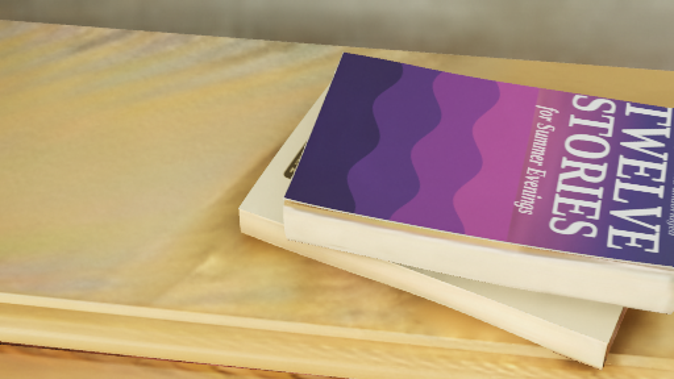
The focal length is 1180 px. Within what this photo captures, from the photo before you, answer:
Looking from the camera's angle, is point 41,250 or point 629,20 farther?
point 629,20

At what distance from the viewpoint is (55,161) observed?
1.926 ft

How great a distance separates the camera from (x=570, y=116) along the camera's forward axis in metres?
0.539

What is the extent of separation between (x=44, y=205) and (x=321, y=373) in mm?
160

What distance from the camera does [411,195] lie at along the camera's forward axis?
1.650 ft

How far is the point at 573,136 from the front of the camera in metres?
0.530

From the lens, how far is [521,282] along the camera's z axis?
19.54 inches

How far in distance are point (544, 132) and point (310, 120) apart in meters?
0.117

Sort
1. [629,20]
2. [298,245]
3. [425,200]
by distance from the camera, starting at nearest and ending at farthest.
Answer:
1. [425,200]
2. [298,245]
3. [629,20]

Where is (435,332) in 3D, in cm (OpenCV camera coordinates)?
(4.3, 6.2, 51.3)

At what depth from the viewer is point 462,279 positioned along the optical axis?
0.513m

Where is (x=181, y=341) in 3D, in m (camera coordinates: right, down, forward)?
(-0.069, 0.067, 0.521)

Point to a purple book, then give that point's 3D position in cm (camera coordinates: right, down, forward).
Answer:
(491, 208), at (6.5, 0.8, 49.8)

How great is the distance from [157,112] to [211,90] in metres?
0.031

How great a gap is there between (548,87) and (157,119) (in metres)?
0.203

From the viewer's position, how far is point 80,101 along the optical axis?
616 millimetres

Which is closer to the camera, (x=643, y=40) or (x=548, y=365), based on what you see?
(x=548, y=365)

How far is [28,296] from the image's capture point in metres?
0.531
